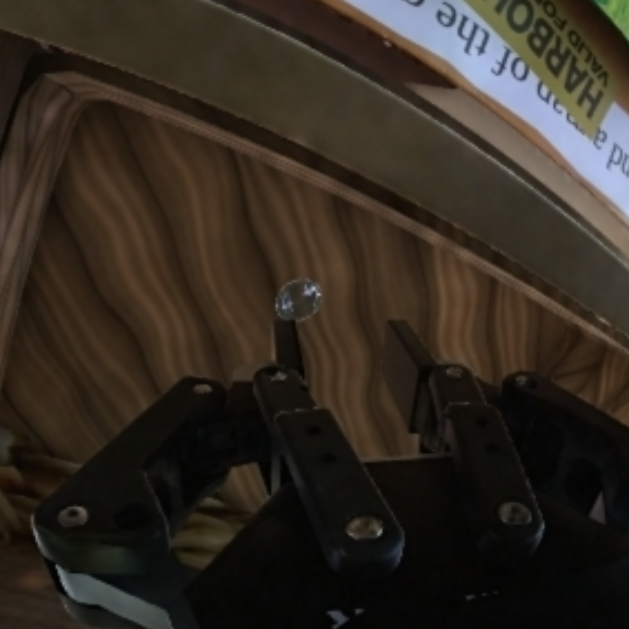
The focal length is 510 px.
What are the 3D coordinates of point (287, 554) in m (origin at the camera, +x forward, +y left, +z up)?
(0.074, 0.004, -0.038)

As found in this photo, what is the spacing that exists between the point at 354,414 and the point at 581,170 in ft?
0.47

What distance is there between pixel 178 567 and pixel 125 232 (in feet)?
0.40

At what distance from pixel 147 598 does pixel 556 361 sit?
0.24 meters

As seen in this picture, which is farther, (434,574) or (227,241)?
(227,241)

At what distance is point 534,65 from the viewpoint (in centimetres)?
13.3

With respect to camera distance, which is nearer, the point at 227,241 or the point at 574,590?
the point at 574,590

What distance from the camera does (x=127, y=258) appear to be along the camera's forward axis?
171mm

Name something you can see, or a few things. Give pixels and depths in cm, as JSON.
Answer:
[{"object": "glass gem", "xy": [290, 298], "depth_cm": 18.5}]

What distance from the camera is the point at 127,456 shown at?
89 millimetres

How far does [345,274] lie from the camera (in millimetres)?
197

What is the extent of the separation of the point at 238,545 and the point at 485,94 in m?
0.13

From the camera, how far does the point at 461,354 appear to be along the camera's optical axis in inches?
9.18

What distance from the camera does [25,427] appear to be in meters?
0.19

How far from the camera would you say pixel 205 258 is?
0.18 metres

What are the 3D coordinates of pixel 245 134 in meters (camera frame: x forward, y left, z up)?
(0.095, 0.013, 0.035)

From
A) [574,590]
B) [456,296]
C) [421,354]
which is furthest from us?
[456,296]

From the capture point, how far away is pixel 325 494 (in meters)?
0.08
